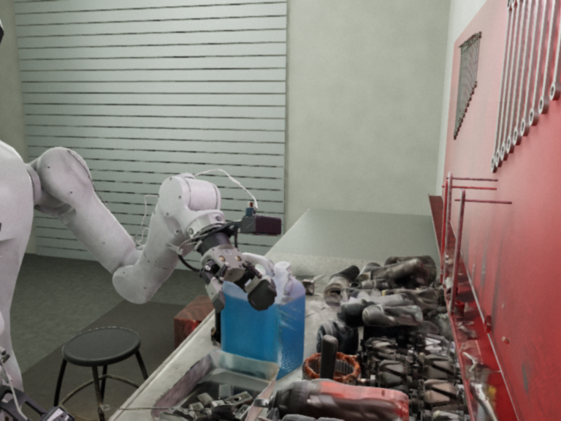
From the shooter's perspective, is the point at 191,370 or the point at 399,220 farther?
the point at 399,220

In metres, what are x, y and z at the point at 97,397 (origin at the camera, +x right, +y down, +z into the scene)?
(-0.682, 0.695, 1.873)

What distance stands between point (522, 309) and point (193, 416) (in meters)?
0.590

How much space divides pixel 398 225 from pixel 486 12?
1259 mm

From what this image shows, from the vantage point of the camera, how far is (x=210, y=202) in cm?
95.3

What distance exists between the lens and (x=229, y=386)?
3.516ft

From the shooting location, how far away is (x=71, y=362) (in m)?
1.894

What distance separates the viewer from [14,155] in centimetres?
94.5

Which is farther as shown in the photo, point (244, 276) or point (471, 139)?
point (471, 139)

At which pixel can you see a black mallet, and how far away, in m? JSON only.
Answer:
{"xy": [329, 366], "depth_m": 0.917}

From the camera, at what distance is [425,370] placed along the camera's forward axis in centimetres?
103.5

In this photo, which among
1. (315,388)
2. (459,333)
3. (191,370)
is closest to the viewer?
(315,388)

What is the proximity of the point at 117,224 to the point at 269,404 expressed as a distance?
0.594 metres

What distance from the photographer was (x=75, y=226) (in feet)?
3.561

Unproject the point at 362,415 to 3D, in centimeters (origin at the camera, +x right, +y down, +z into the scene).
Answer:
(11.1, 27.8, 69.1)

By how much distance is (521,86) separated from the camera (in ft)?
3.028

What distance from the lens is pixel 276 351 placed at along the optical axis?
1.097 m

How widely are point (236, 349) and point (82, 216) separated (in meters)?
0.450
